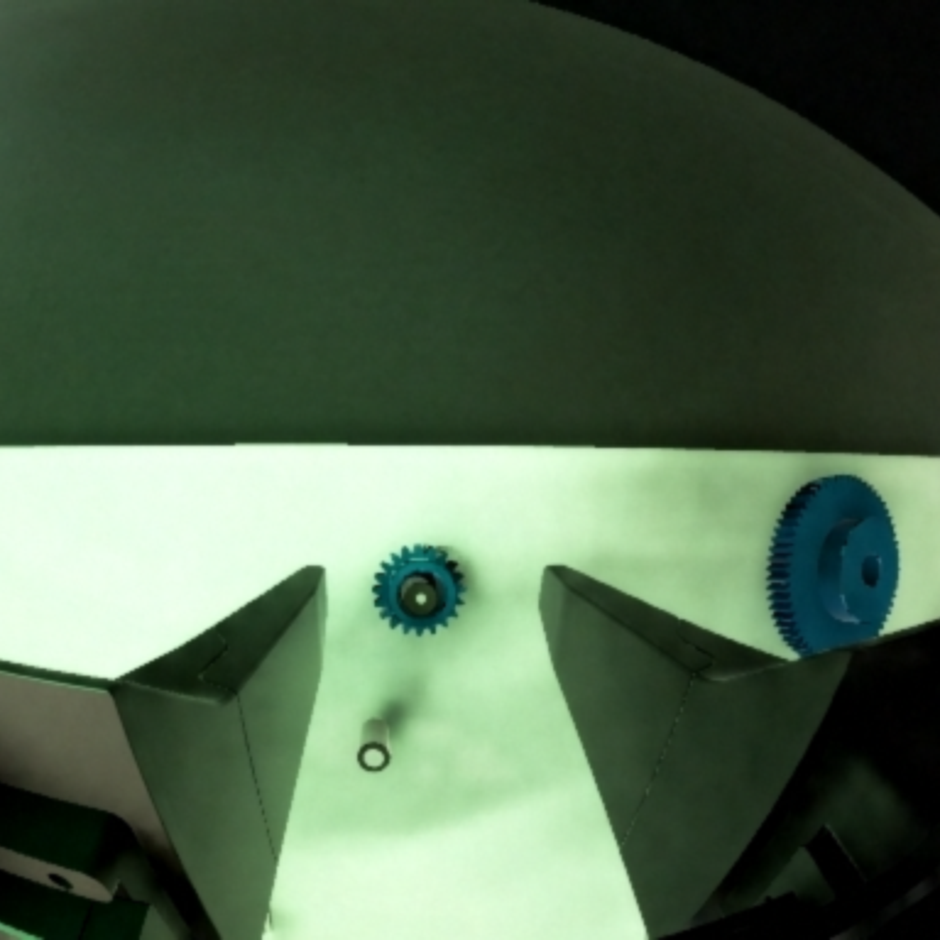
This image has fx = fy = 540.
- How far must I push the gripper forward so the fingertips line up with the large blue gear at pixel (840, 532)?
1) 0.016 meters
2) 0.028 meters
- 1) 0.016 meters
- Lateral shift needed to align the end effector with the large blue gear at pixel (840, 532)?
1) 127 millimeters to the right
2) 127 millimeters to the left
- 1) 127 millimeters to the right
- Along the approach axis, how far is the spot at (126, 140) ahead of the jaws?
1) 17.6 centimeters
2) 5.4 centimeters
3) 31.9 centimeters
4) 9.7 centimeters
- 4) 9.7 centimeters
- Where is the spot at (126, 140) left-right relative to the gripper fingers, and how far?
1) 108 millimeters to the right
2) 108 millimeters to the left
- 2) 108 millimeters to the left
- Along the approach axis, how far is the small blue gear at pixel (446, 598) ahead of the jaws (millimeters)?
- 8 millimeters
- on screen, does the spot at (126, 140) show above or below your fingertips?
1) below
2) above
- 2) above
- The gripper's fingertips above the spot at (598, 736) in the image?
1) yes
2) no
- 1) yes
